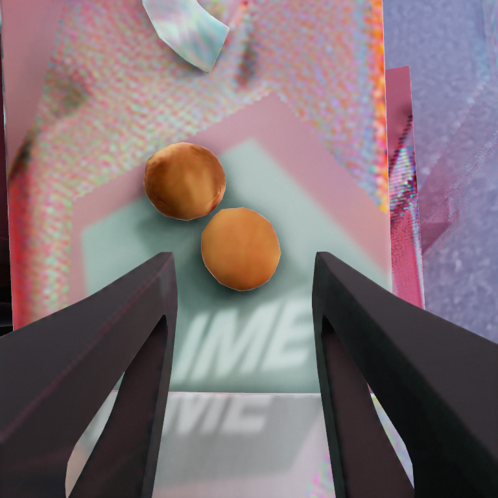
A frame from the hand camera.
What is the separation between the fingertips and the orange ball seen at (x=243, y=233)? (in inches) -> 0.7
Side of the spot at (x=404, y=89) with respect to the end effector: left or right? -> right
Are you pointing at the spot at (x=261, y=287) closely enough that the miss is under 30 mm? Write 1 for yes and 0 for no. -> 1
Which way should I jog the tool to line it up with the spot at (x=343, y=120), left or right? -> right
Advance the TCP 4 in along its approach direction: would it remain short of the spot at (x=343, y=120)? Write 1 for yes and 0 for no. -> 0
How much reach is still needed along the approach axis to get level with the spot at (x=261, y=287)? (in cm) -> 1.6
